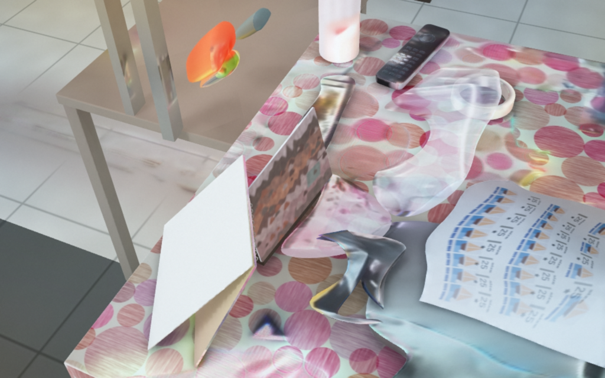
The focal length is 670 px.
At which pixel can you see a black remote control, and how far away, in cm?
(393,68), 113.1 cm

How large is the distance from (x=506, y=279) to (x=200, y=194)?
1.283 ft

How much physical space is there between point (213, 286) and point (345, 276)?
6.64 inches

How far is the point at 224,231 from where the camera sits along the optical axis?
2.471ft

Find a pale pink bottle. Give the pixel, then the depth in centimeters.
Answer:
(337, 38), 113.7 centimeters

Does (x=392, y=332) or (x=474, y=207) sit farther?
(x=474, y=207)

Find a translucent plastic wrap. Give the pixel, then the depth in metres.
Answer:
(416, 181), 0.952 metres

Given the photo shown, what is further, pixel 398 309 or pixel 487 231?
pixel 487 231

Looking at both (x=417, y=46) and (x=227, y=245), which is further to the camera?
(x=417, y=46)

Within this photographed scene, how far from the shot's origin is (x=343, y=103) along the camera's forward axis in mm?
1076

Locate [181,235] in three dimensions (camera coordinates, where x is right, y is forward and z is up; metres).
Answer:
(-0.154, 0.846, -0.060)

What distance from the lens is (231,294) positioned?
71.0 centimetres

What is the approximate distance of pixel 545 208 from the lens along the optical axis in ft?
2.94

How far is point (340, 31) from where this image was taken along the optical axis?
1.13 metres

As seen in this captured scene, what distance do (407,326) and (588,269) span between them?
0.23 m

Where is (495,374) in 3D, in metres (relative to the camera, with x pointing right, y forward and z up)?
(0.209, 0.721, -0.200)

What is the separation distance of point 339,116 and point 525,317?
0.44 meters

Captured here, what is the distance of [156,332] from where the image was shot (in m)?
0.78

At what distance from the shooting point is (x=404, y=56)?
115.6cm

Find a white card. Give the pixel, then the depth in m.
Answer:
(205, 251), 0.767 m

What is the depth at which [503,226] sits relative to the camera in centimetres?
86.0
